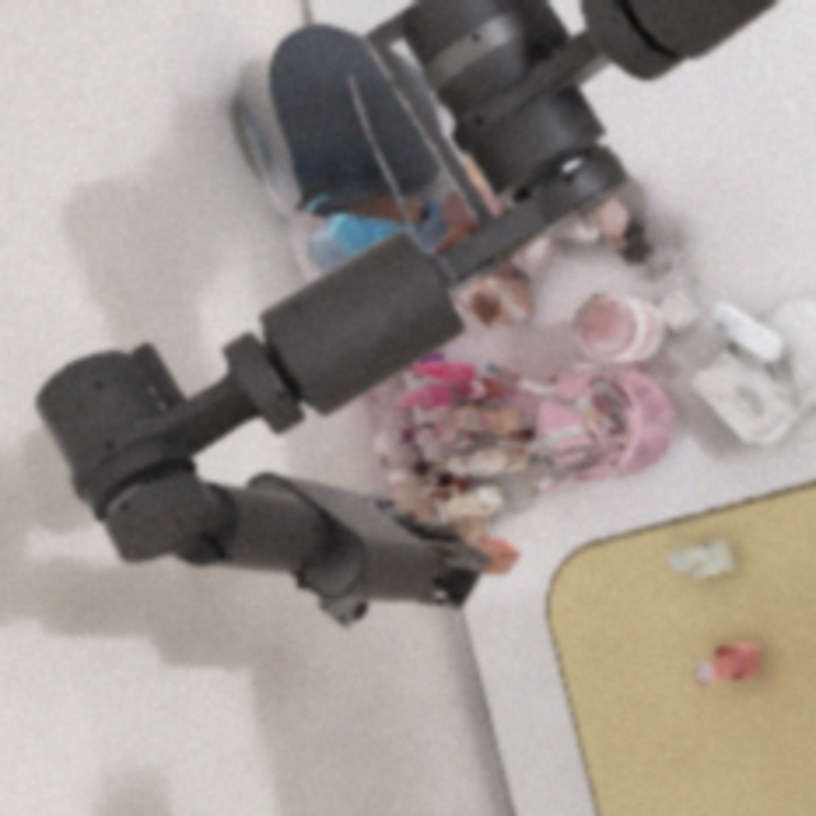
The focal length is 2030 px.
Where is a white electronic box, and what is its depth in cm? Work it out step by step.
Location: (733, 400)
Edge pixels: (711, 407), (815, 303)
Size in the image = sqrt((815 - 711)**2 + (407 - 303)**2) = 147 px
Real size ~ 11.6 cm
Distance from the camera = focal length * real size / size in the image = 2030 * 11.6 / 147 = 160.2 cm
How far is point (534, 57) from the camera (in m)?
1.071
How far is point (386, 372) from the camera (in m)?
1.081
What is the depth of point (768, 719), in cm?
136.0
